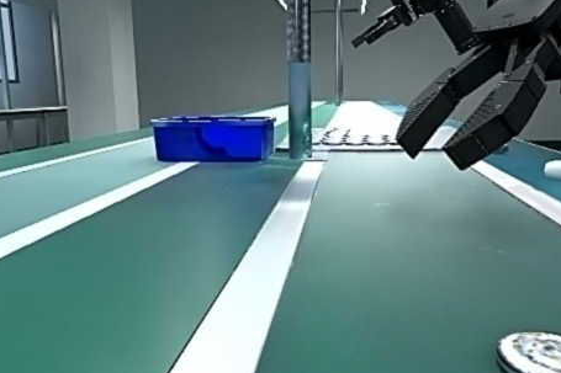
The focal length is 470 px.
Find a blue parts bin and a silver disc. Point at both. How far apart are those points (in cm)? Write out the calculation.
Blue parts bin: at (201, 136), depth ~ 83.4 cm
Silver disc: at (518, 356), depth ~ 20.8 cm
Difference in the image plane ~ 29.2 cm
Depth difference = 83.4 - 20.8 = 62.6 cm
Straight-line distance = sqrt(difference in the image plane**2 + depth difference**2) = sqrt(29.2**2 + 62.6**2) = 69.1 cm
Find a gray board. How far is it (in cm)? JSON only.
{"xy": [349, 148], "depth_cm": 96.6}
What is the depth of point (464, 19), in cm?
140.2
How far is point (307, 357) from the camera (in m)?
0.22
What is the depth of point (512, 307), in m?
0.27
